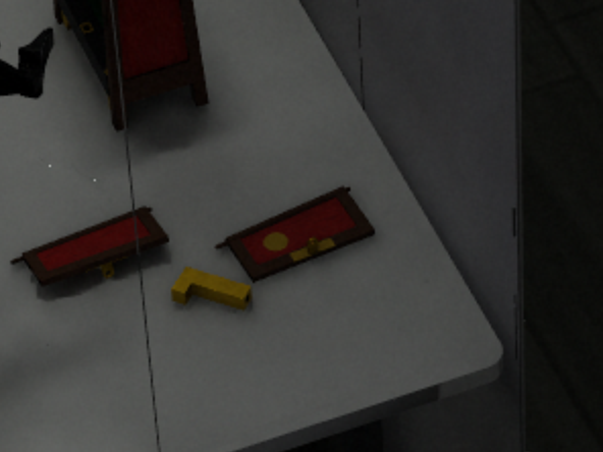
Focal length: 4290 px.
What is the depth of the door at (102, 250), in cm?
460.5
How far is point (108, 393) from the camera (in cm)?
439.2
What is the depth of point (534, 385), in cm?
537.3
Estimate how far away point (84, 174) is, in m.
4.616
